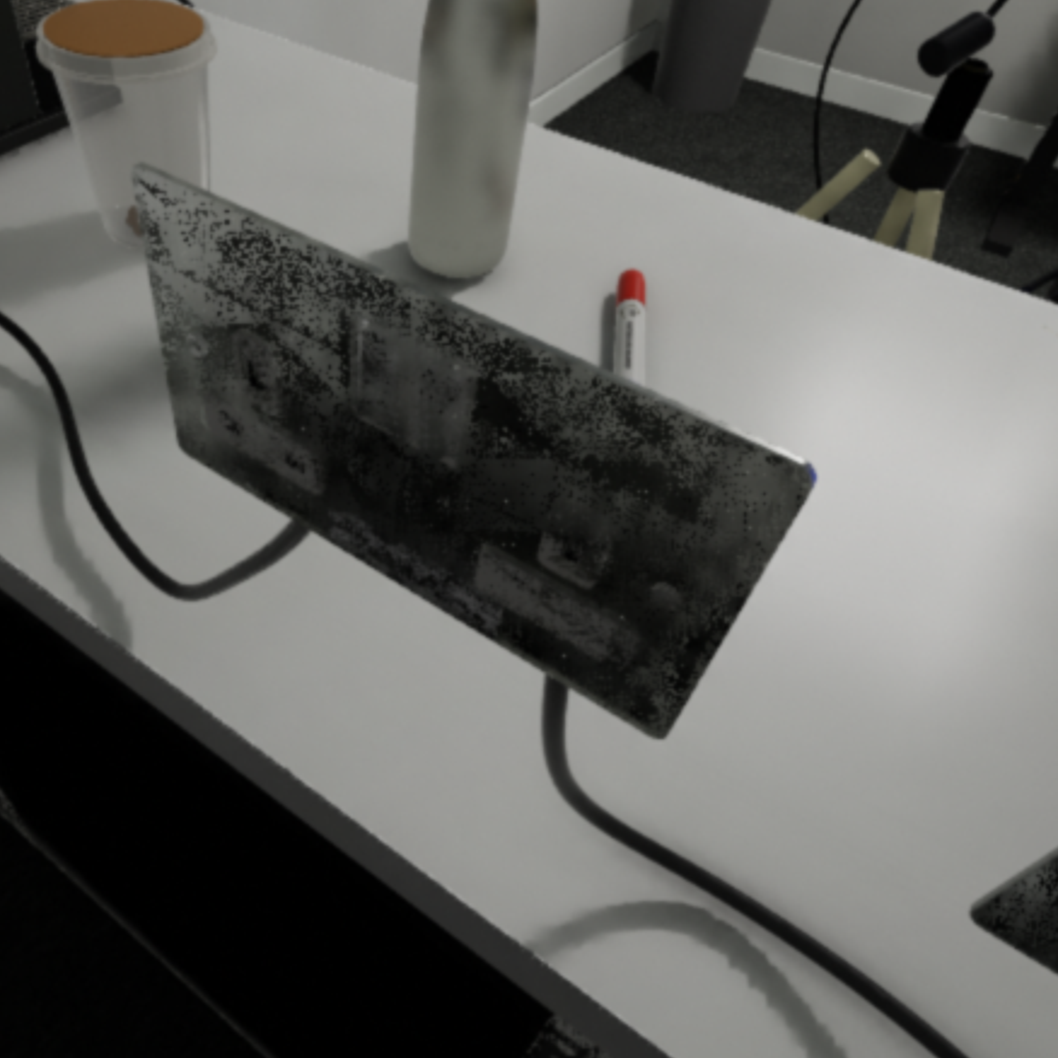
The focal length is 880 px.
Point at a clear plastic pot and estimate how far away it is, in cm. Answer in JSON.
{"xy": [107, 80], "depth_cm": 50.1}
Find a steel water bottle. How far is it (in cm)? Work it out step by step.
Position in the image: (455, 146)
Opposite edges: (418, 81), (531, 94)
Span in the image = sqrt((531 - 418)^2 + (94 - 81)^2) = 114 px
True span ≈ 6.7 cm
Depth = focal length * true span / span in the image = 880 * 6.7 / 114 = 51.7 cm
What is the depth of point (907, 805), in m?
0.352
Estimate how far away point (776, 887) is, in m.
0.327
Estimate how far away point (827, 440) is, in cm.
50.2
